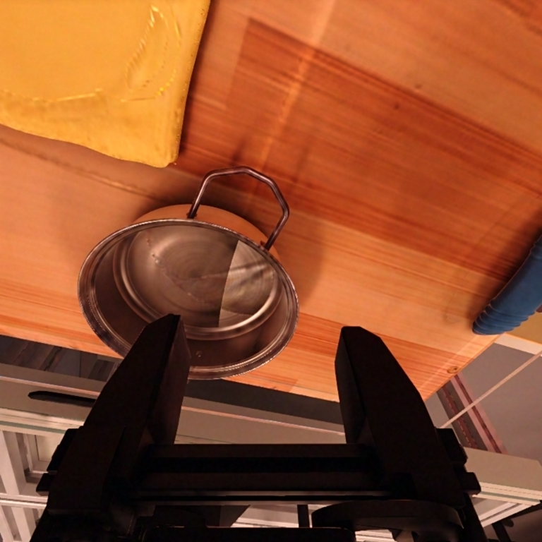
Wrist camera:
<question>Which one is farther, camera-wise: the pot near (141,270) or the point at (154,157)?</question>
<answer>the pot near (141,270)</answer>
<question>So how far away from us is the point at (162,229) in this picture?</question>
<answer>roughly 15.3 centimeters</answer>
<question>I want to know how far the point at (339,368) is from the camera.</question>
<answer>roughly 10.7 centimeters</answer>
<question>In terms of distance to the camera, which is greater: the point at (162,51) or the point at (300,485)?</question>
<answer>the point at (162,51)</answer>
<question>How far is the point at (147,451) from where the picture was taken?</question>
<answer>roughly 7.7 centimeters</answer>
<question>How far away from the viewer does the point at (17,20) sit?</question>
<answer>roughly 10.2 centimeters</answer>
